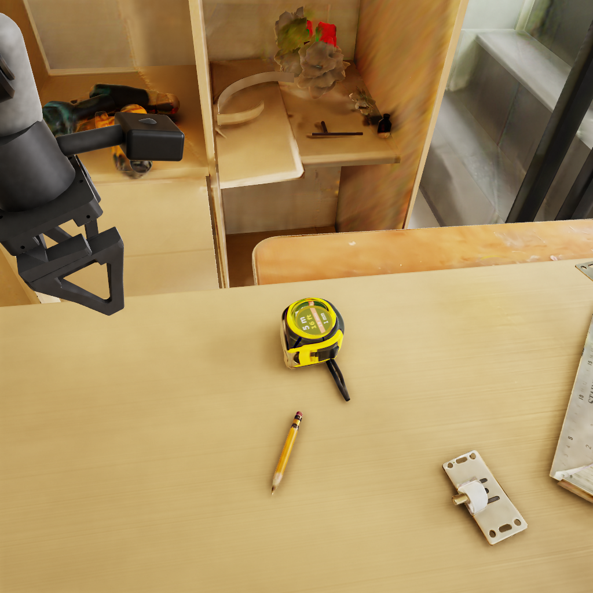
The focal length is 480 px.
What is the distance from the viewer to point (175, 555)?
37.3 centimetres

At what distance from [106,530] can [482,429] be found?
13.48 inches

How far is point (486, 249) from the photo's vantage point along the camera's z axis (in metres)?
0.658

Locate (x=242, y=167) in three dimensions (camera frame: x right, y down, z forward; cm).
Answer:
(-9.9, -23.9, 88.5)

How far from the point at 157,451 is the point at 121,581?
0.102m

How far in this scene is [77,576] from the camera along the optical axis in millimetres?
361

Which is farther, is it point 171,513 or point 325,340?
point 325,340

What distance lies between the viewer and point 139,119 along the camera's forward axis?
0.354 meters

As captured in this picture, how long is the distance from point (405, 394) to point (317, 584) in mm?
190

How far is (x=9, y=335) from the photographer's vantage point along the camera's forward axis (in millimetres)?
509

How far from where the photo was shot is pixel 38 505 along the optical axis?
0.394 m

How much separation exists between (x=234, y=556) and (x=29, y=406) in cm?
24.0

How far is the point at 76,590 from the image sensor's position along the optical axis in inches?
13.97

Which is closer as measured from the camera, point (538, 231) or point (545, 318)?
point (545, 318)

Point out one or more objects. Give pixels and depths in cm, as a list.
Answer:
- yellow tape measure (308, 318): 48.6 cm
- yellow pencil (285, 460): 42.0 cm
- metal plate (497, 510): 39.9 cm

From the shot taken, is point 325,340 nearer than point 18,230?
No

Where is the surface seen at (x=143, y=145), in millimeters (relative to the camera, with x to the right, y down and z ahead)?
(-109, -107, 341)

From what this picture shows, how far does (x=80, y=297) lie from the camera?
35.4cm
